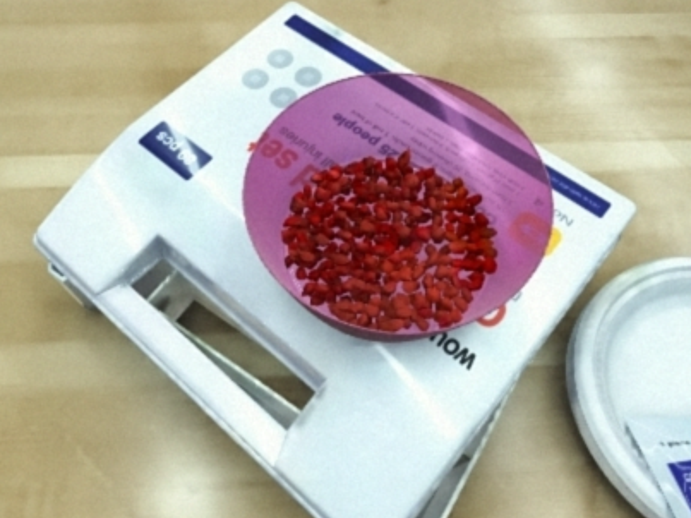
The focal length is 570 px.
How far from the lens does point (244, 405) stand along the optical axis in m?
0.251

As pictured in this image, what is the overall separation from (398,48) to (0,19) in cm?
31.2

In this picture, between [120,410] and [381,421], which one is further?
[120,410]

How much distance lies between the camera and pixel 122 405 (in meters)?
0.293

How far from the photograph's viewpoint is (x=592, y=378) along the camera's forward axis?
0.962ft

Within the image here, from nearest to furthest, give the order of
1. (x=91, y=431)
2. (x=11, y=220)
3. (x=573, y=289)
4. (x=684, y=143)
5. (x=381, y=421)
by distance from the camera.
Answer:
(x=381, y=421), (x=573, y=289), (x=91, y=431), (x=11, y=220), (x=684, y=143)

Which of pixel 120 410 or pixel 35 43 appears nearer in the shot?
pixel 120 410

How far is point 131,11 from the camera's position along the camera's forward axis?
0.448 m

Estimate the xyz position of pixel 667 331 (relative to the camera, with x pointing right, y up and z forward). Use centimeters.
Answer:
(17.4, -4.0, 32.5)

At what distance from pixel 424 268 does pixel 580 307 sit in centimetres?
13.9

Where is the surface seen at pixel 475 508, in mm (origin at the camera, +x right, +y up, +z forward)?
(62, -122, 283)

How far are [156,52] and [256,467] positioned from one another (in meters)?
0.313

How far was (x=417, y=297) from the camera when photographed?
0.245 metres

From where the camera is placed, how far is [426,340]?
0.247 metres

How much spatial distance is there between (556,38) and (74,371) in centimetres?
42.0

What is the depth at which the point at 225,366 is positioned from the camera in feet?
0.895

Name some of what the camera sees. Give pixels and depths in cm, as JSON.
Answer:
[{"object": "pink bowl", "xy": [354, 105], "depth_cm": 26.0}]

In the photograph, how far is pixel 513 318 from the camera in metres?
0.252
